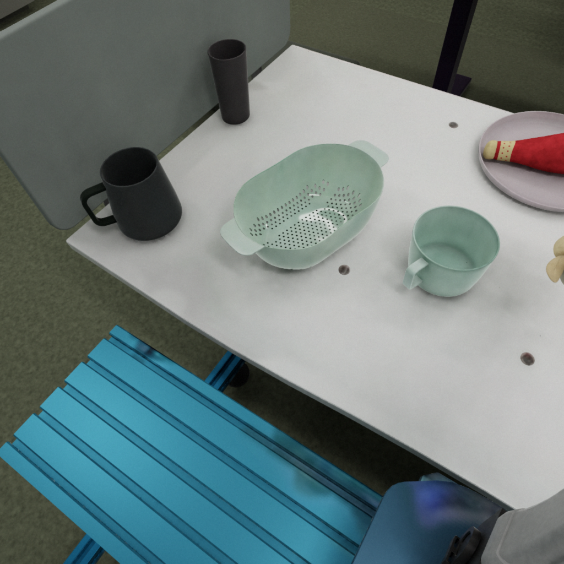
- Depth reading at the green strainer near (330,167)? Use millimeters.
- Its depth is about 799 millimetres.
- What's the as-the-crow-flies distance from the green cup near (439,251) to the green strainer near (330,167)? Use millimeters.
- That's roughly 241 millimetres.
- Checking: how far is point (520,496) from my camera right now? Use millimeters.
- About 543 millimetres from the camera.
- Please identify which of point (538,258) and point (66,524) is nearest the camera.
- Point (538,258) is nearer the lens.
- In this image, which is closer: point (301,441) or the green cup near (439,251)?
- The green cup near (439,251), by the look of it.
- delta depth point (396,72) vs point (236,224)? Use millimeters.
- Around 1368 millimetres, I think.
